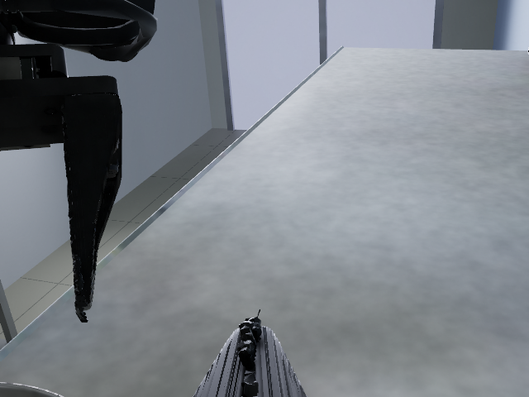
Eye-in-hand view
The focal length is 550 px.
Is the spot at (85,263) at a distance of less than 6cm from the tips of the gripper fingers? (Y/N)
N
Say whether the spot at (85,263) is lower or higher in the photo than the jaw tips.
higher
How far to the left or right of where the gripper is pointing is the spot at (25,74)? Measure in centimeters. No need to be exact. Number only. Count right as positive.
-9
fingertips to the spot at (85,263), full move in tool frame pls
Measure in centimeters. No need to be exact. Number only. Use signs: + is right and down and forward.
[-6, 5, 9]
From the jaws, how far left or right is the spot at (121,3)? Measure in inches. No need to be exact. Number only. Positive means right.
-2
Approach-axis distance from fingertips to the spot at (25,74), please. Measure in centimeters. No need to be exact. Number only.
13
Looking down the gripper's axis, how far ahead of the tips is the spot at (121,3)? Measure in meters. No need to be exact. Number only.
0.12
